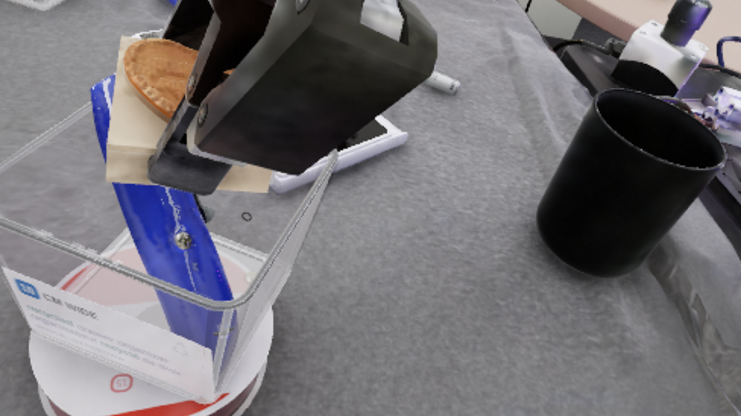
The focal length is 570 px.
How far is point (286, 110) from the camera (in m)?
0.12
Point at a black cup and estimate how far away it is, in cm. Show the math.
Position in the image: (615, 202)
Endpoints: (557, 258), (678, 106)
Apparent span = √((678 − 557)² + (258 − 106)²) = 194 px
Real span ≈ 12.7 cm
Depth = focal length × real span ÷ apparent span = 570 × 12.7 ÷ 194 = 37.3 cm
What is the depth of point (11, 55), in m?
0.41
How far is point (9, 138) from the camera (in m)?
0.35
